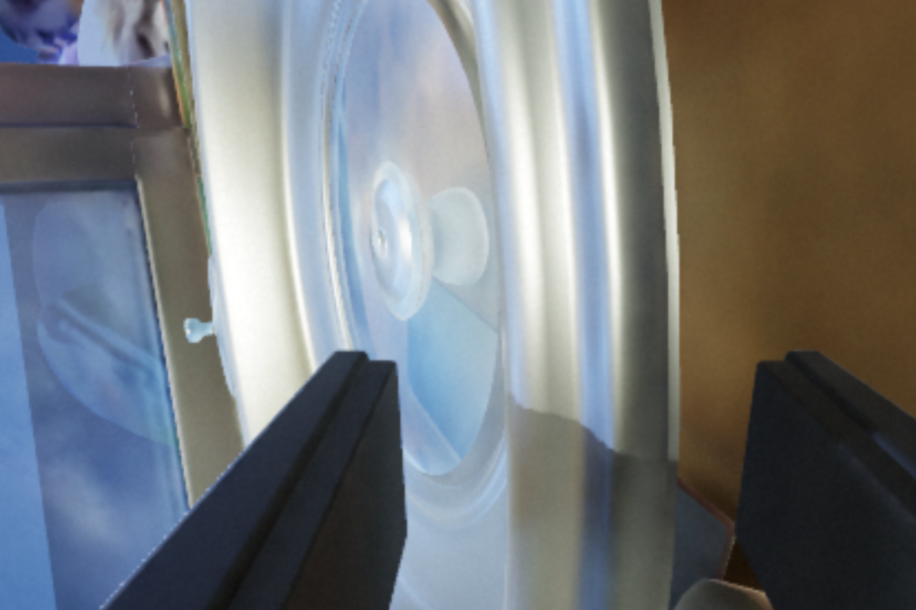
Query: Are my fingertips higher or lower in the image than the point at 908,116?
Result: lower
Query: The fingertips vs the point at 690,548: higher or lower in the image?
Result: higher
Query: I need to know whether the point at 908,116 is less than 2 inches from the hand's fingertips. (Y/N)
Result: N
